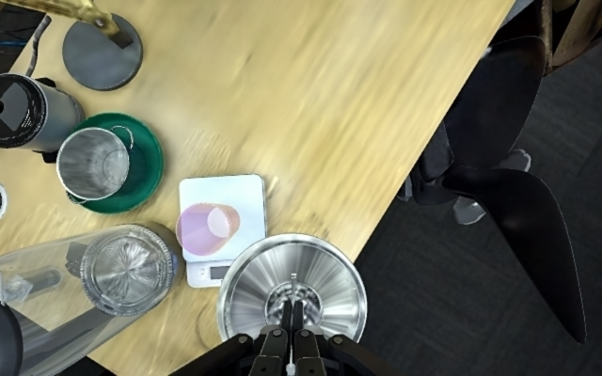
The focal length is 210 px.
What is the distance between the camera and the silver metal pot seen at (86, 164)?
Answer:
0.40 m.
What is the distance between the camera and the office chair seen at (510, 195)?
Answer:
0.47 m.
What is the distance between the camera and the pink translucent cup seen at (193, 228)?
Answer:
0.33 m.
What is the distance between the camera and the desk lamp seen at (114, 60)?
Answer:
0.40 m.
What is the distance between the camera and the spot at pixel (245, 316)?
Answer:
0.17 m.
